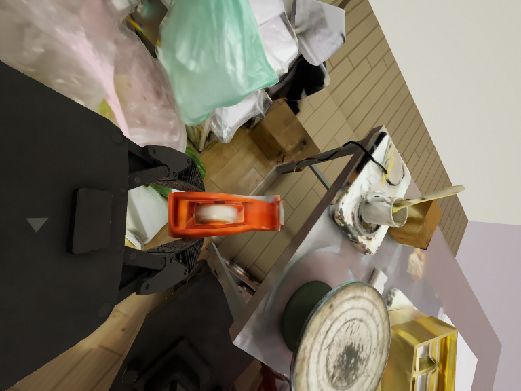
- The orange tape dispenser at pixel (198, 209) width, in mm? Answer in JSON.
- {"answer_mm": 46}
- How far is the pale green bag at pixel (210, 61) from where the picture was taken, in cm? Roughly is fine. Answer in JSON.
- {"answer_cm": 26}
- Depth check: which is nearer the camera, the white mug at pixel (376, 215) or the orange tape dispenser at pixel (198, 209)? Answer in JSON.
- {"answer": "orange tape dispenser"}
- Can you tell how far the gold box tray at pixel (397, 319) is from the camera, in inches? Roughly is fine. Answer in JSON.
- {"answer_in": 20}
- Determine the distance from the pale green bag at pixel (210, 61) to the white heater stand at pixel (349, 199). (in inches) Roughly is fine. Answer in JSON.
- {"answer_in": 18}
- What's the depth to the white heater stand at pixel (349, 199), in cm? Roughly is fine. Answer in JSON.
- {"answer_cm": 46}
